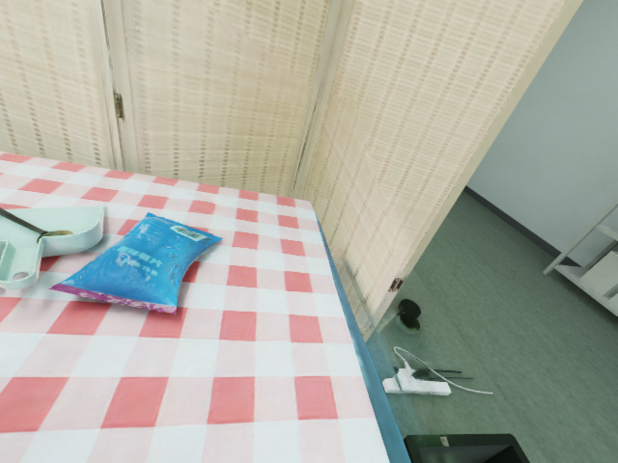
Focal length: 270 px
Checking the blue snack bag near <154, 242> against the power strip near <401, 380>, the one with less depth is the blue snack bag.
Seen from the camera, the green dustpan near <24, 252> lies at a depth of 29.6 centimetres.
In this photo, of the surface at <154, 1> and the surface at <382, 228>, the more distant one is the surface at <382, 228>.
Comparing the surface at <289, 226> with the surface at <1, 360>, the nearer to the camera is the surface at <1, 360>.
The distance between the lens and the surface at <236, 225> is 47.0 centimetres.
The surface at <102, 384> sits 23.7 centimetres from the camera.
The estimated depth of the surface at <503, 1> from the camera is 61.0 centimetres.
